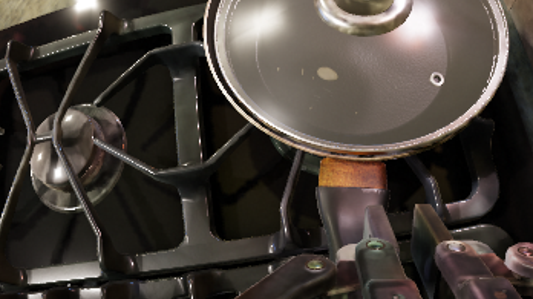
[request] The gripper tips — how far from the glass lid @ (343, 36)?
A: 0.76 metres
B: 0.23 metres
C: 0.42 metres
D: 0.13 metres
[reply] D: 0.13 metres
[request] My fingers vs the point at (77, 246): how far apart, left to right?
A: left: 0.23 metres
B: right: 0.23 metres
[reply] A: left: 0.23 metres
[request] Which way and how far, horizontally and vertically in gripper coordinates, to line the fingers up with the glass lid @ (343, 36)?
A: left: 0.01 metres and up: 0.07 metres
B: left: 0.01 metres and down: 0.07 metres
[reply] A: left: 0.01 metres and up: 0.07 metres
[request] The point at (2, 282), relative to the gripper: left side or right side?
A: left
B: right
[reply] A: left
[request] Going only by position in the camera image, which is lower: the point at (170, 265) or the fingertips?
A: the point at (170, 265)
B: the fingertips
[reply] A: the point at (170, 265)
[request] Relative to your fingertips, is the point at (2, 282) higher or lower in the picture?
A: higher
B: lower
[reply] B: lower
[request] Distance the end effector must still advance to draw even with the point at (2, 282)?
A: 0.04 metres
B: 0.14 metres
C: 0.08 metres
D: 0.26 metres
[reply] C: 0.08 metres
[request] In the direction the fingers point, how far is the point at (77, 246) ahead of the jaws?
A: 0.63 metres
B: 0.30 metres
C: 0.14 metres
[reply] C: 0.14 metres
